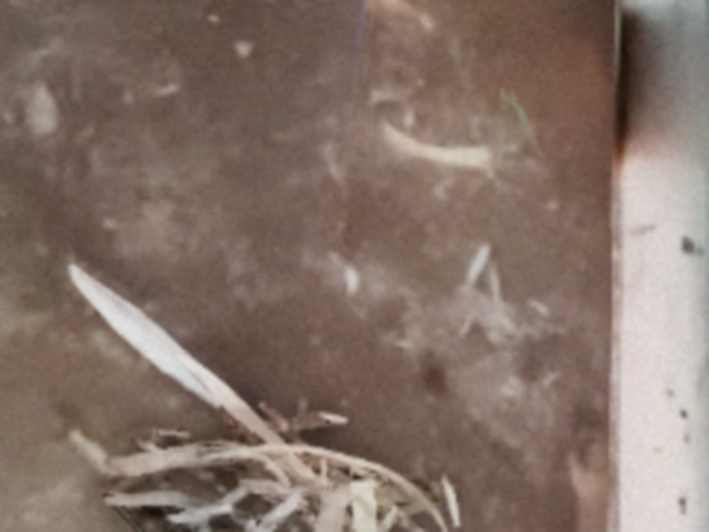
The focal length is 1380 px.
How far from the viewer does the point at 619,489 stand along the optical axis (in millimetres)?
457

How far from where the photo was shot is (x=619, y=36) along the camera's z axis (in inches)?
21.47

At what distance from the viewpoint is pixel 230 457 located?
0.501 metres

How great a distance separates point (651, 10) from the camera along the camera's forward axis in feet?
1.752

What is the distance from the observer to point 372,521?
1.630 feet

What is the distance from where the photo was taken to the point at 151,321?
1.715ft

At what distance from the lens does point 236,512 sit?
494mm

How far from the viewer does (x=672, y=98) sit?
1.691ft
